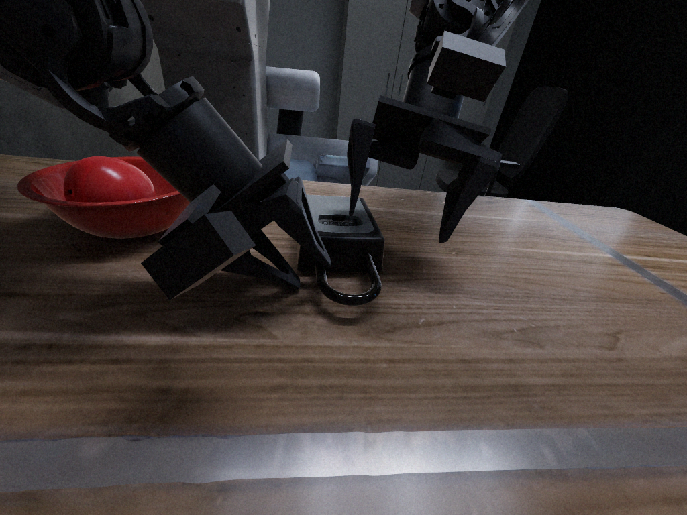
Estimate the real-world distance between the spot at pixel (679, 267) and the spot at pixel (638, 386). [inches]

12.3 in

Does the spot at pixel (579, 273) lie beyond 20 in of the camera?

No

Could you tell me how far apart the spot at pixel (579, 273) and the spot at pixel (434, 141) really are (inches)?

10.3 in

